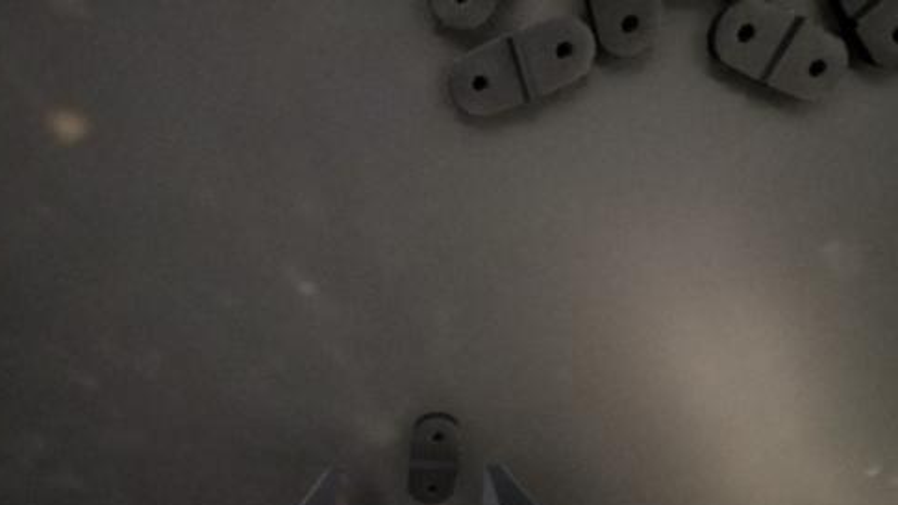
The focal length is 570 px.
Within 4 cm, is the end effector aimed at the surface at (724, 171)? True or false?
false

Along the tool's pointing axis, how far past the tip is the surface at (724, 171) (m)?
approximately 0.011 m

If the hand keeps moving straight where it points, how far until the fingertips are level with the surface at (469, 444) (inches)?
approximately 0.4 in

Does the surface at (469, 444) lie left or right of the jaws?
right

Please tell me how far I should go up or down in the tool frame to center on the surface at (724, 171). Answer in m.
up 0.058 m

